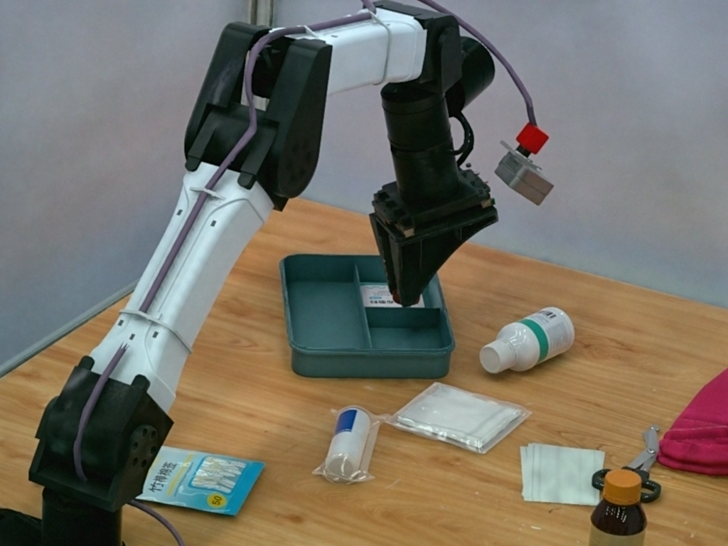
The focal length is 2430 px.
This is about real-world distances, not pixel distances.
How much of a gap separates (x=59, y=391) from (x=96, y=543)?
1.120ft

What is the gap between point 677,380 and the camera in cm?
227.6

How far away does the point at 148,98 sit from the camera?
2451 millimetres

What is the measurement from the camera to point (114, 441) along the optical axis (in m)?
1.84

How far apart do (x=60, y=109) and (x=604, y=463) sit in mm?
621

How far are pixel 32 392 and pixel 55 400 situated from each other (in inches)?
11.78

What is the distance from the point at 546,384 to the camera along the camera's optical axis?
225.3 cm

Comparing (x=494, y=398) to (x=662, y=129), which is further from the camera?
(x=662, y=129)

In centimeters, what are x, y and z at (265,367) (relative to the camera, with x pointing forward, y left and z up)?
(225.3, 9.1, -8.8)

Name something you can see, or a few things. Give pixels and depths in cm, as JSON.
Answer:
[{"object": "white wrapped cylinder", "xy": [335, 467], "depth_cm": 205.2}, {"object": "blue printed packet", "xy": [209, 490], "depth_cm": 202.0}, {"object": "white gauze pack", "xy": [478, 416], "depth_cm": 215.8}, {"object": "dark green tray", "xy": [407, 346], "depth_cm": 230.5}, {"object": "white rectangular sheets", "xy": [558, 478], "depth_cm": 208.4}]

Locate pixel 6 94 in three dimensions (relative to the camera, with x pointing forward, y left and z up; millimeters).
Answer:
(2221, 327, 163)

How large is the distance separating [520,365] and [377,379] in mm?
134

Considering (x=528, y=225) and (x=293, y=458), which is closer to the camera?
(x=293, y=458)

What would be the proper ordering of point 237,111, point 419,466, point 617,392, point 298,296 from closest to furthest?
1. point 237,111
2. point 419,466
3. point 617,392
4. point 298,296

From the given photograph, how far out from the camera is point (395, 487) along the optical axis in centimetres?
206.5

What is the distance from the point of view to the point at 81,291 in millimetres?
2427

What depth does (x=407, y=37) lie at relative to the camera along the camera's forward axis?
207.9cm

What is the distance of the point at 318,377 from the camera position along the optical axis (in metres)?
2.24
